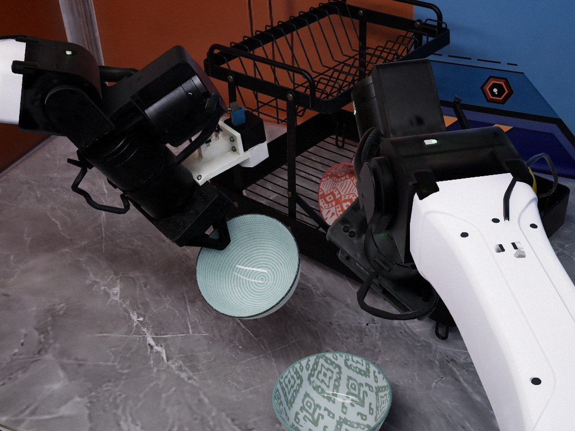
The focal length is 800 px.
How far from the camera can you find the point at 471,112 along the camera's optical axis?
1.249 metres

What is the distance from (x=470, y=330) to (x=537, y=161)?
36.15 inches

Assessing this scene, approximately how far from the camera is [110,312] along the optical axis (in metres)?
1.000

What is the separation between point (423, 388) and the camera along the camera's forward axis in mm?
874

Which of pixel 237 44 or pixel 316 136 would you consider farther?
pixel 316 136

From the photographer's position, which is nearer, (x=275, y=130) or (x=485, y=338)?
(x=485, y=338)

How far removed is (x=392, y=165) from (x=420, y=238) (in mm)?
52

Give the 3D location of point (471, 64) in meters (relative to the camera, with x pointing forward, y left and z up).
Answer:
(1.208, -0.277, 0.226)

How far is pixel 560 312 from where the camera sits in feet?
1.162

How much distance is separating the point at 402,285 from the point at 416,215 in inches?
7.55

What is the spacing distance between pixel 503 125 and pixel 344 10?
0.307 meters

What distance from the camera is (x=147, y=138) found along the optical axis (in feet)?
2.361

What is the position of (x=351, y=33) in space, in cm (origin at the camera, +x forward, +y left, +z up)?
(126.5, -10.1, 28.6)

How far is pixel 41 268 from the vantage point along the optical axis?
1.083 m

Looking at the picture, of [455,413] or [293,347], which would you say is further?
[293,347]

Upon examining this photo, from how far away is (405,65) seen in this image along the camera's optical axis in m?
0.535

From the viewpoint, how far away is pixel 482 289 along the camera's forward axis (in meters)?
0.373
